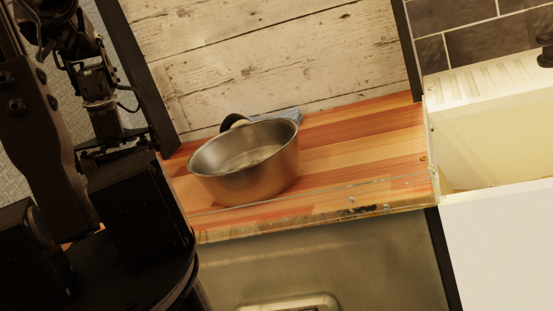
| more distant of point column 237, row 268 / point column 33, row 205 | point column 237, row 268 |
| the round metal container at column 229, row 175 distance from lens (inches) | 19.0 |
| nearer of point column 296, row 292 and point column 134, row 205 | point column 134, row 205 |
| sensor-to-point column 136, row 165 distance (inches) | 9.7 |
| depth reading for point column 239, row 282 (inches) | 20.9 |
| Euclidean the round metal container at column 229, row 175–point column 167, row 164 (inches) | 8.7 |
| point column 167, row 164 camera distance (inches) | 26.8 |
